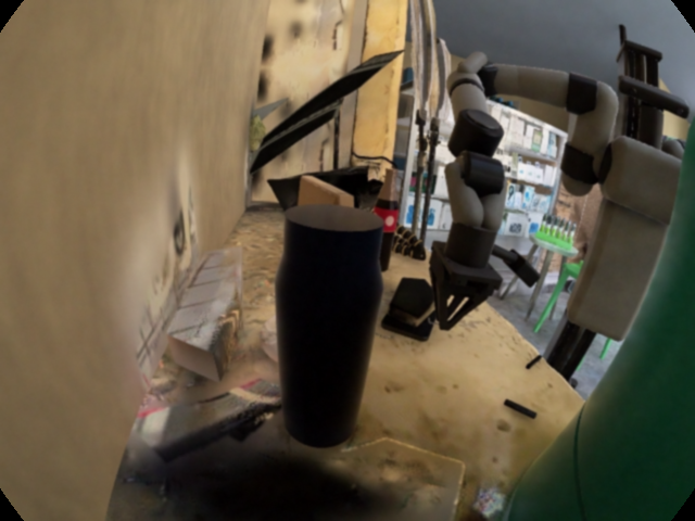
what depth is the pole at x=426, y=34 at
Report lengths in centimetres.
52.3 centimeters.
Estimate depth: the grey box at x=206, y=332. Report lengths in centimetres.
29.5 centimeters.
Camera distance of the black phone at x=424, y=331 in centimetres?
41.1 centimeters.
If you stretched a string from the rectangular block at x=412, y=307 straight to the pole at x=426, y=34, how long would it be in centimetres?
63.5 centimeters.
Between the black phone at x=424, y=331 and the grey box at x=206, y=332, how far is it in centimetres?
30.1 centimeters.
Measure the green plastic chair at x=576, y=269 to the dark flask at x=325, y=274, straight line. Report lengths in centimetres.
152.6 centimeters.
